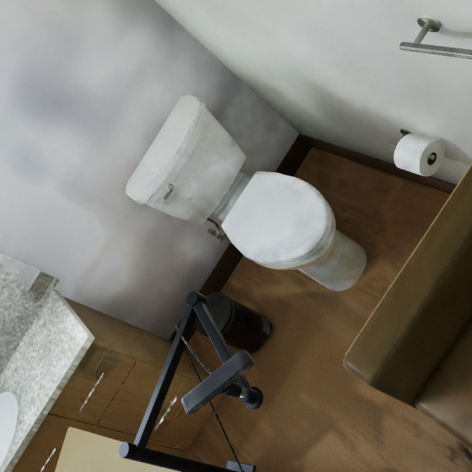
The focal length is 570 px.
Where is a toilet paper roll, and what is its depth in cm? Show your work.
Location: (416, 149)
Endpoints: (395, 146), (442, 162)
Size in the image = sqrt((442 - 395)^2 + (162 - 146)^2) = 50 px
True size: about 15.6 cm
Distance = focal length * true size / size in the image = 570 * 15.6 / 50 = 177.8 cm
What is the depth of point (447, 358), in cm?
158.1
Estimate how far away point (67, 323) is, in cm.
226.1
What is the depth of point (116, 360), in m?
2.274
